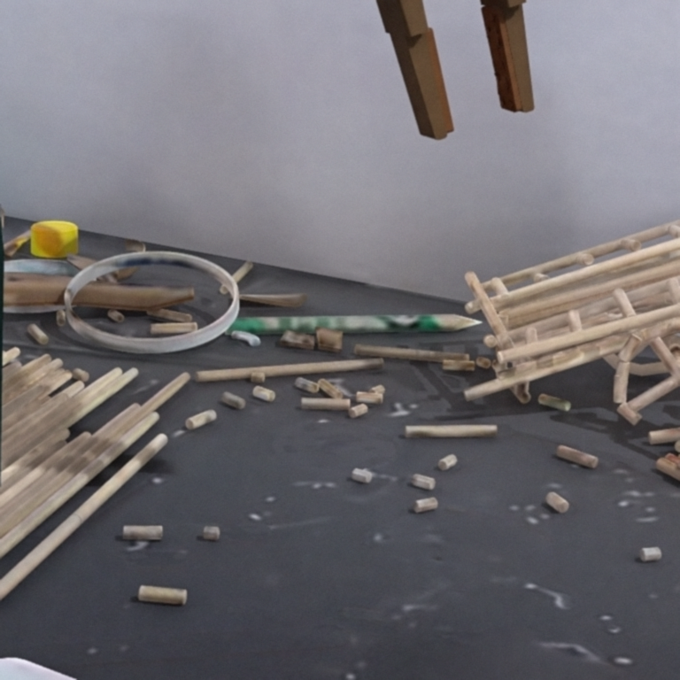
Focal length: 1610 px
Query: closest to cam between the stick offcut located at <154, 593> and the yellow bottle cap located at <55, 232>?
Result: The stick offcut.
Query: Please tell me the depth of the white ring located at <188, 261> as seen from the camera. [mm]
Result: 850 mm.
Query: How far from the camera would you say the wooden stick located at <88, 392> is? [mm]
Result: 689 mm.
